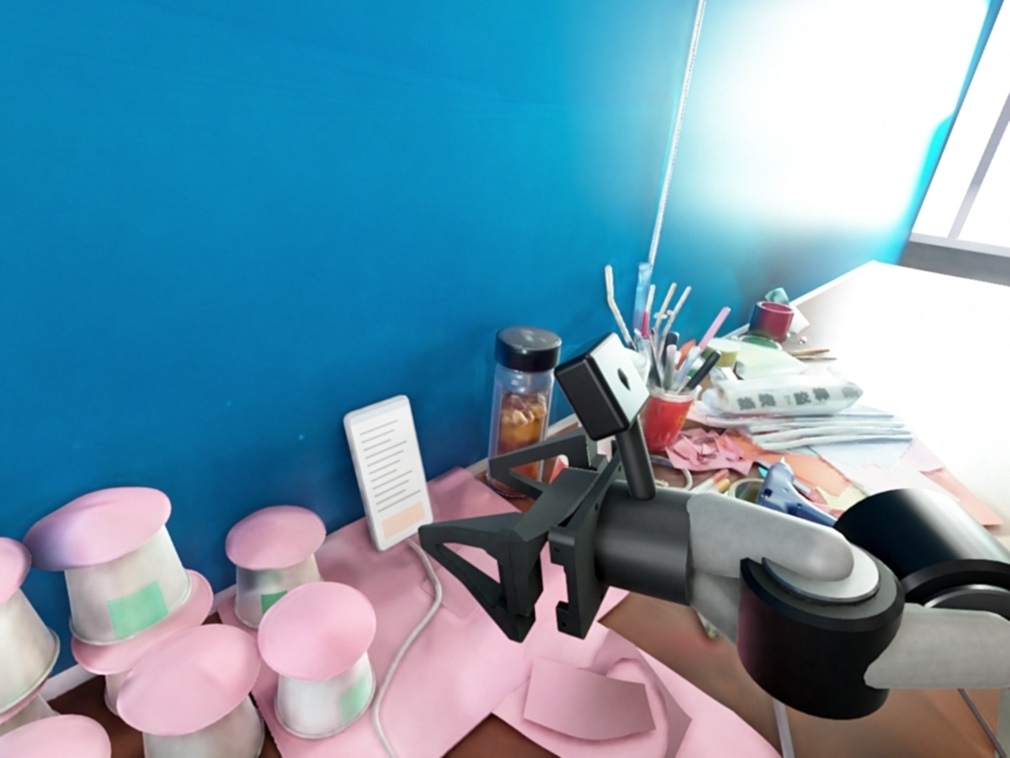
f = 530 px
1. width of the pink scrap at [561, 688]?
1.9 in
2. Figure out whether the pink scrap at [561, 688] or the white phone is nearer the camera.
the pink scrap
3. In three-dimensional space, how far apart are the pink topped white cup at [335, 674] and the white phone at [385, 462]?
8.5 in
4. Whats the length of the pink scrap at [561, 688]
3.7 in
